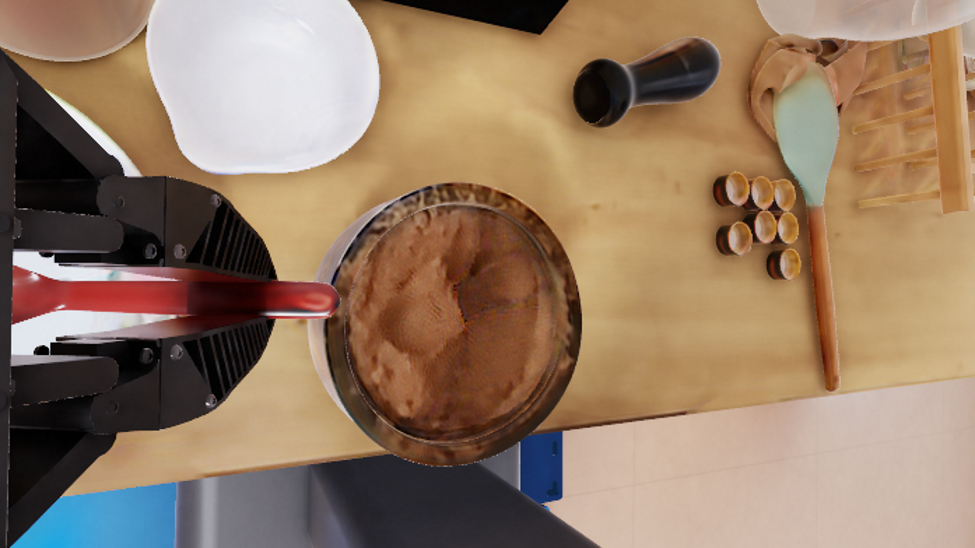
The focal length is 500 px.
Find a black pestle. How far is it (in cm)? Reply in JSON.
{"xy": [602, 106], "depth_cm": 35.2}
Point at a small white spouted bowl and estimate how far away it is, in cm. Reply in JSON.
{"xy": [242, 48], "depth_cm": 28.6}
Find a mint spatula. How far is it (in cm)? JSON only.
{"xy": [799, 123], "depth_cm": 46.9}
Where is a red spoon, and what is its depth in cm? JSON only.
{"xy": [311, 299], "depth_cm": 17.4}
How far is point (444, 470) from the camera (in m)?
0.515
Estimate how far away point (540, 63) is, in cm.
37.1
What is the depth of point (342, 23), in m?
0.286
